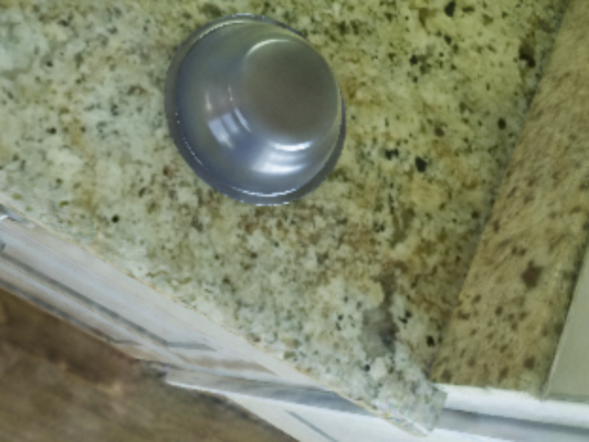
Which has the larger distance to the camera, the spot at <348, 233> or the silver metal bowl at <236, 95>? the spot at <348, 233>
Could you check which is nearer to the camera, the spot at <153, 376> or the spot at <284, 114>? the spot at <284, 114>
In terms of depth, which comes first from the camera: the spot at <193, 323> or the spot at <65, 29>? the spot at <65, 29>
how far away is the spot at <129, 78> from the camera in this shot 0.478 m
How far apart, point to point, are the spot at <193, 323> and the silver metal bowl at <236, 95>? 0.247 m
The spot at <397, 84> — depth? 0.574 m
